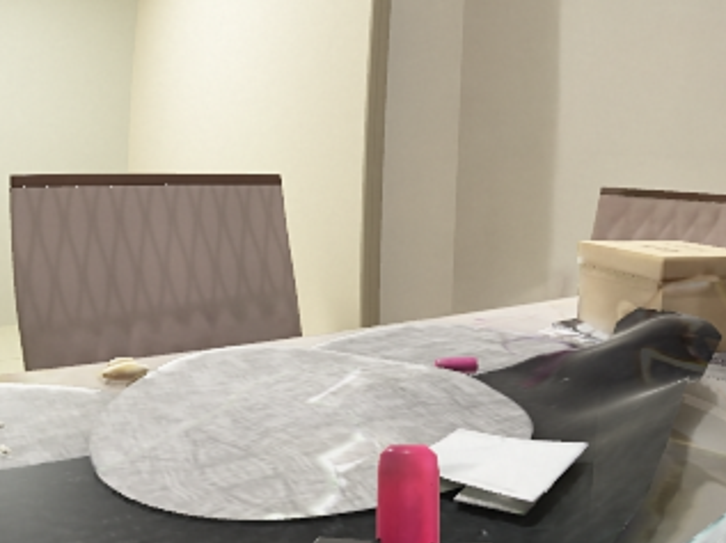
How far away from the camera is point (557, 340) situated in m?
0.773

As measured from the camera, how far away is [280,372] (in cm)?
63.0

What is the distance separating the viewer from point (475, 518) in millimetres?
351

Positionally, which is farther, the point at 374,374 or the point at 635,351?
the point at 374,374

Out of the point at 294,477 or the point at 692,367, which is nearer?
the point at 294,477

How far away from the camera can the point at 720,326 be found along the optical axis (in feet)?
2.175

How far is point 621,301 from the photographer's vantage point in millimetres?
701

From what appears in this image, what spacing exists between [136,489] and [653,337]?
44.0cm

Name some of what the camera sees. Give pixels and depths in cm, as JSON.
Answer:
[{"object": "white folded paper", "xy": [484, 468], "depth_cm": 38.2}]

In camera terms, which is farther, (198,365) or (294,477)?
(198,365)

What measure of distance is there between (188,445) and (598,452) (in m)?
0.275

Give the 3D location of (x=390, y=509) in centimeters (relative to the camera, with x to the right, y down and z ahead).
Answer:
(0.3, 3.2, 8.6)

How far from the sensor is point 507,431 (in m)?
0.468

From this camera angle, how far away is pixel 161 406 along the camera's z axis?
1.708 feet

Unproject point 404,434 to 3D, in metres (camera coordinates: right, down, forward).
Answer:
(0.028, 0.116, 0.465)

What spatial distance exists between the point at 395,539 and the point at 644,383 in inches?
18.99

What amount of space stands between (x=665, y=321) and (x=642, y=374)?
78 mm

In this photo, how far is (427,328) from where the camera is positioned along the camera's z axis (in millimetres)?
832
